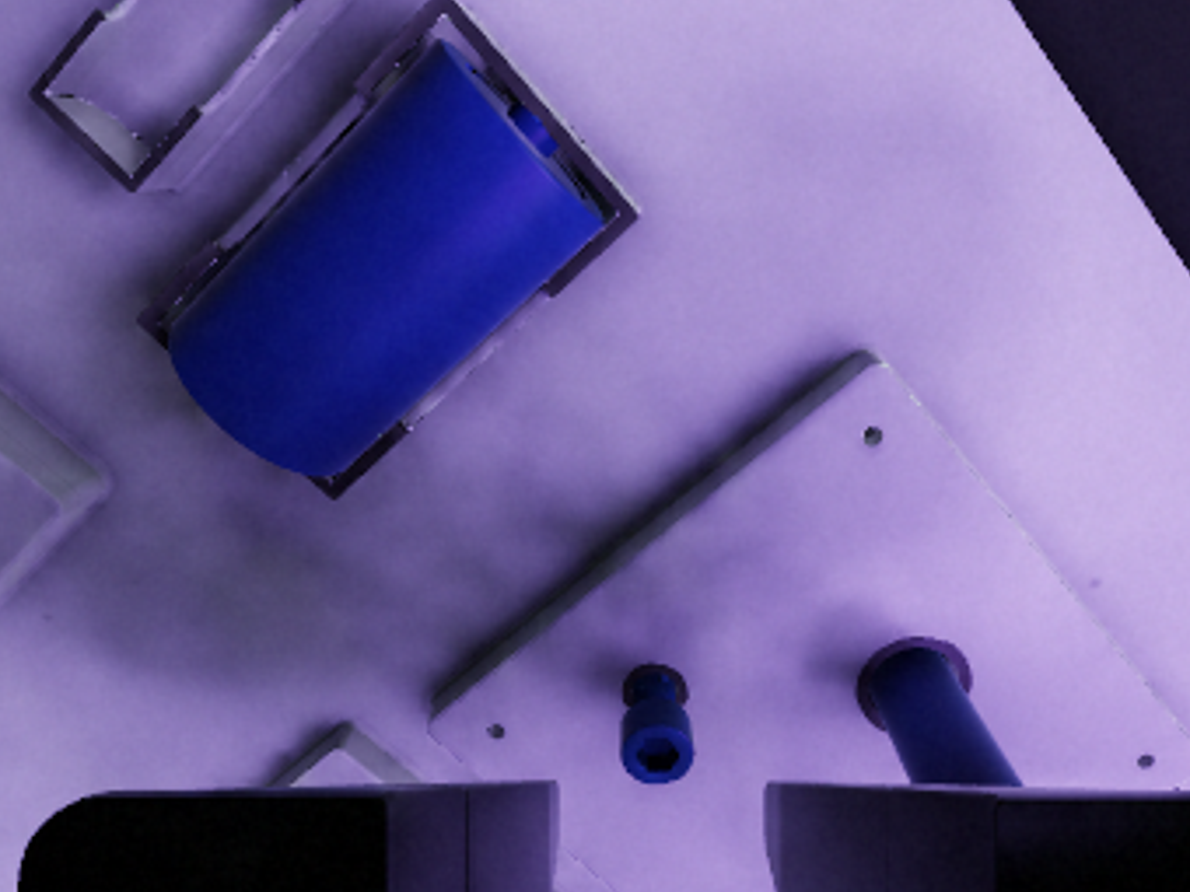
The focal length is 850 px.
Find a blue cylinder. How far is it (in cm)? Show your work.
Location: (925, 750)
Opposite edges: (899, 756), (976, 708)
Size in pixels = sqrt((976 - 899)^2 + (756 - 708)^2) = 91 px
Physical size: about 1.5 cm
Depth = focal length * physical size / size in pixels = 850 * 1.5 / 91 = 14.0 cm
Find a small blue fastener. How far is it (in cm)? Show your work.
Location: (656, 736)
Opposite edges: (658, 672), (658, 783)
Size in pixels = 783 - 672 = 111 px
Physical size: about 2.0 cm
Depth = focal length * physical size / size in pixels = 850 * 2.0 / 111 = 15.3 cm
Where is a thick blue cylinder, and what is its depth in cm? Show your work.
Location: (362, 260)
Opposite edges: (234, 439), (535, 116)
Size in pixels = sqrt((535 - 234)^2 + (439 - 116)^2) = 442 px
Physical size: about 6.1 cm
Depth = focal length * physical size / size in pixels = 850 * 6.1 / 442 = 11.7 cm
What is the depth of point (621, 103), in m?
0.135
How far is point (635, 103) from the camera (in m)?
0.135
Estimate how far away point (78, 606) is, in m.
0.166
